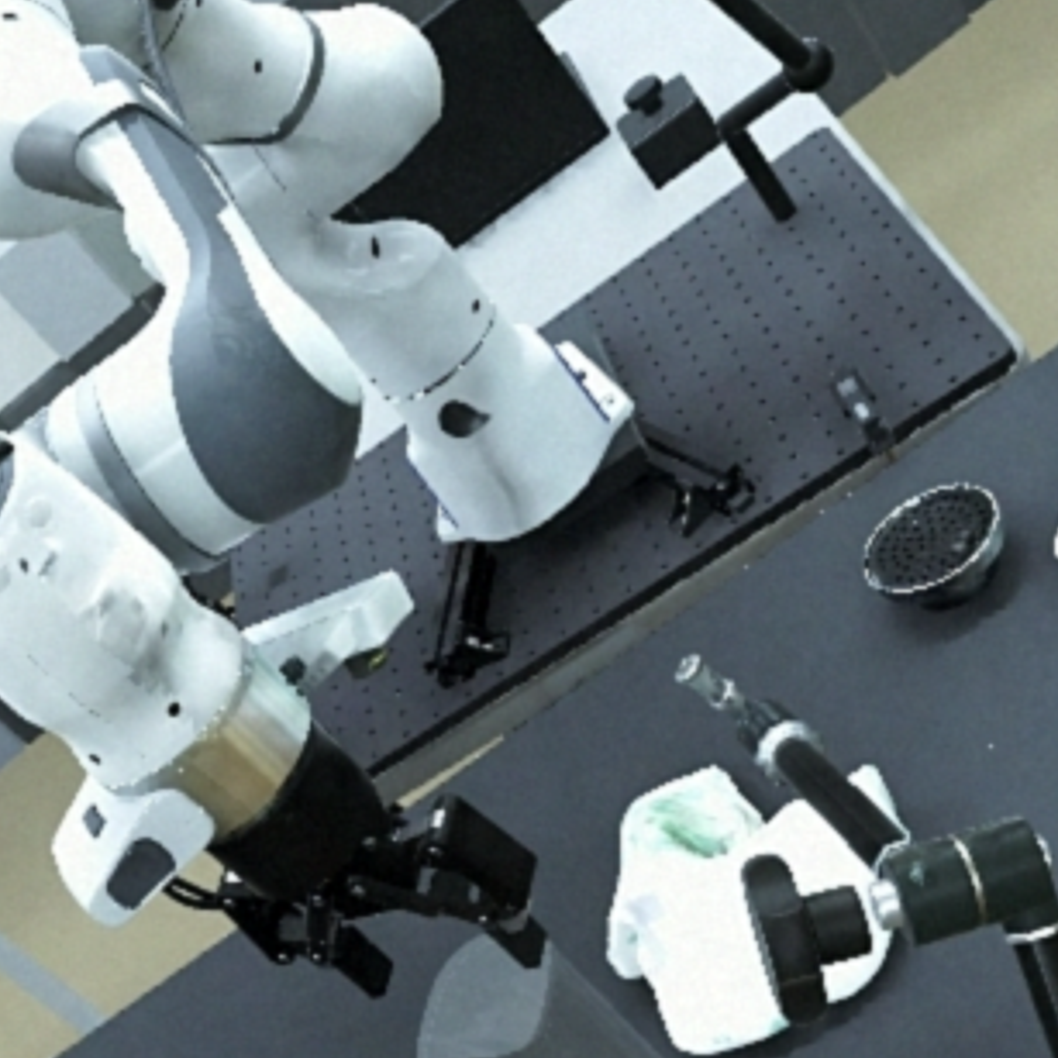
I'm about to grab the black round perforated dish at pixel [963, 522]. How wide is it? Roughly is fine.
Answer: 9 cm
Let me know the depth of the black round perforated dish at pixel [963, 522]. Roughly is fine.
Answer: 119 cm
